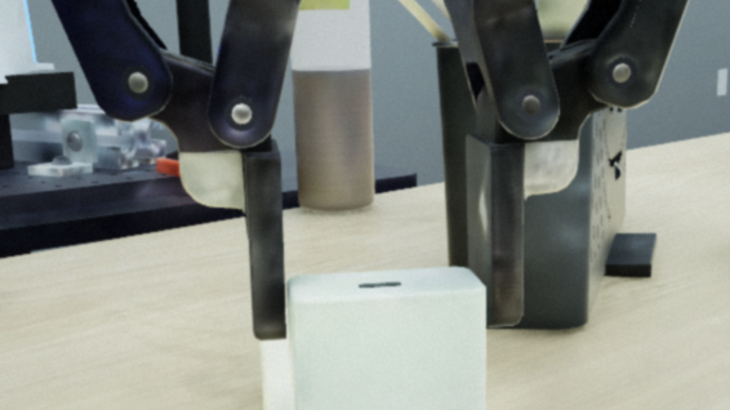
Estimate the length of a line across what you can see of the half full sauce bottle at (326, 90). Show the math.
Real span ≈ 4.7 cm
Edge pixels: (292, 91), (371, 89)
Apparent span = √((371 - 292)² + (91 - 89)²) = 79 px
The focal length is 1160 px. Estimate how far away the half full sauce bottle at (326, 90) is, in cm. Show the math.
Depth = focal length × real span / apparent span = 1160 × 4.7 / 79 = 69.0 cm
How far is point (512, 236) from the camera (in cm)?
23.1
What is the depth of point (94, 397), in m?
0.39
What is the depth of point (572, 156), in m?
0.23
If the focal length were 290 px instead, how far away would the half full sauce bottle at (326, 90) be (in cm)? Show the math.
Depth = focal length × real span / apparent span = 290 × 4.7 / 79 = 17.3 cm
